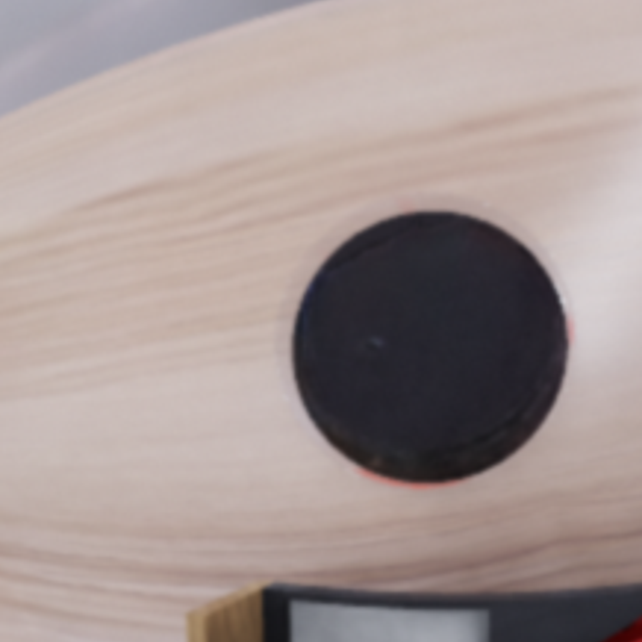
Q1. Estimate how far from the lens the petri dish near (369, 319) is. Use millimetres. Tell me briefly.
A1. Estimated at 174 mm.

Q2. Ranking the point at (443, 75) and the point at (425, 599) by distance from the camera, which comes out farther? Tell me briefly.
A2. The point at (443, 75), by depth.

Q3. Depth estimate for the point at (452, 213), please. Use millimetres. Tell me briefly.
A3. It's about 174 mm away.

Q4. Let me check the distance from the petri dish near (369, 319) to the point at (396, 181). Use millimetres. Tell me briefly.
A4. About 48 mm.

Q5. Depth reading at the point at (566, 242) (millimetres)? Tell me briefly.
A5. Somewhere near 162 mm.

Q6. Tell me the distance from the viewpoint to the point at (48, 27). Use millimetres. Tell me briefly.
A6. 593 mm or so.

